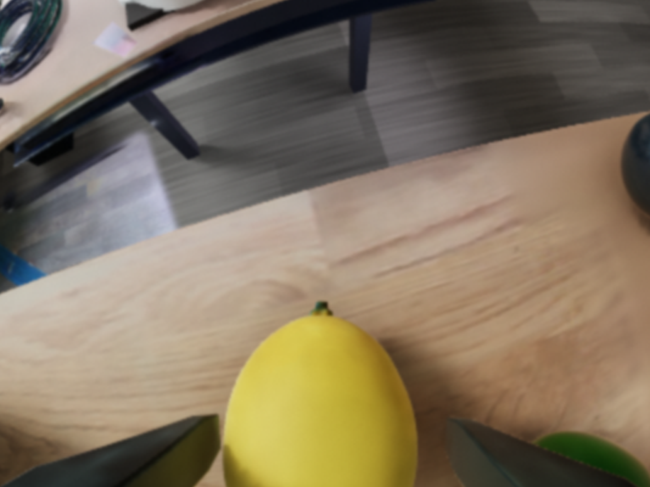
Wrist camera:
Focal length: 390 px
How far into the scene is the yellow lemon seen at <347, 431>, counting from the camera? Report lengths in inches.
It's roughly 3.8 in from the lens.
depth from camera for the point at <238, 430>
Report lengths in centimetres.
Somewhere near 10.3 cm.
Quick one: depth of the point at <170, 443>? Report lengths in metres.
Roughly 0.092 m from the viewpoint.
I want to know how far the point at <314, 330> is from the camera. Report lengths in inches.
It's roughly 4.6 in from the lens.
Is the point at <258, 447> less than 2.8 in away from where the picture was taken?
No
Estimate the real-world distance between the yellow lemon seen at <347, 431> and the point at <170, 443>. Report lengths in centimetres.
Around 4.9 cm, point to point.
